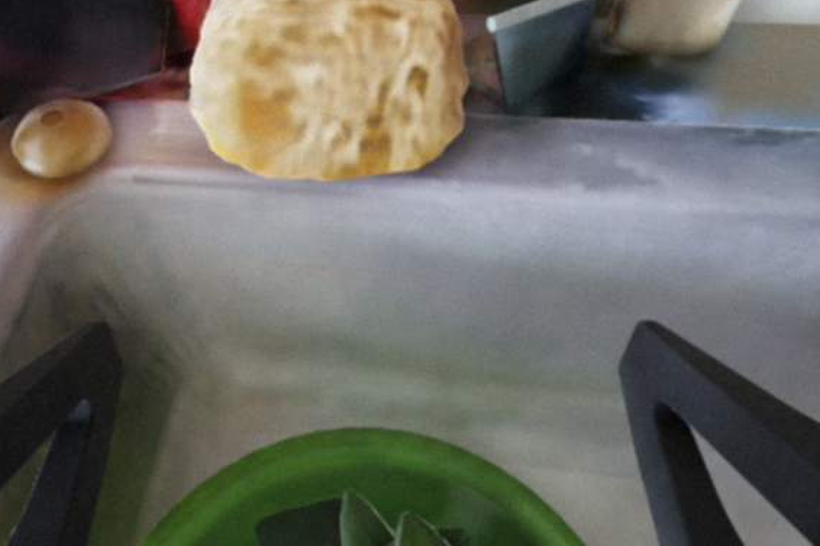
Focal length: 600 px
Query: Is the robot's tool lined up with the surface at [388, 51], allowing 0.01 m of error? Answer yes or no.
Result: no
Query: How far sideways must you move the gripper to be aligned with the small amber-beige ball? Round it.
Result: left by 0.10 m
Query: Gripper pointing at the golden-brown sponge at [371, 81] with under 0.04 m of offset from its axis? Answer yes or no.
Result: yes
